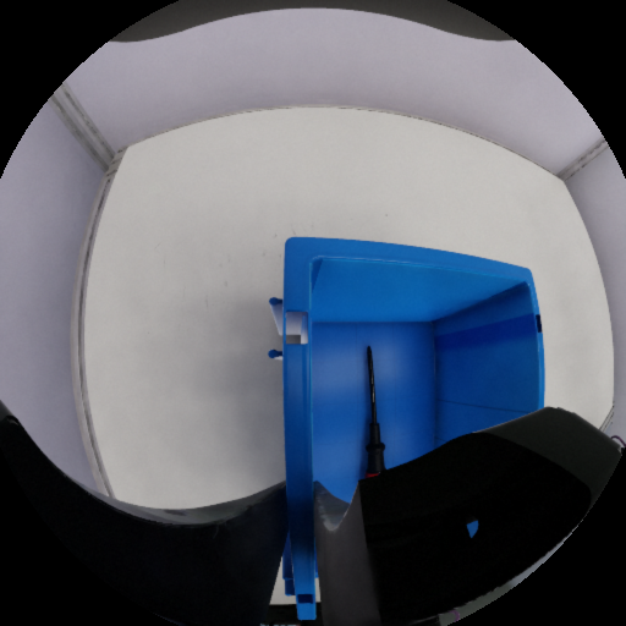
| depth to the screwdriver at x=374, y=432 (cm) | 16.4 |
| pixel x=533, y=303 z distance from camera (cm) | 9.5 |
| pixel x=295, y=186 distance from viewpoint (cm) | 22.9 |
| camera depth of pixel x=478, y=235 (cm) | 23.9 |
| excess range of pixel x=176, y=126 relative to pixel x=351, y=281 (cm) | 15.2 |
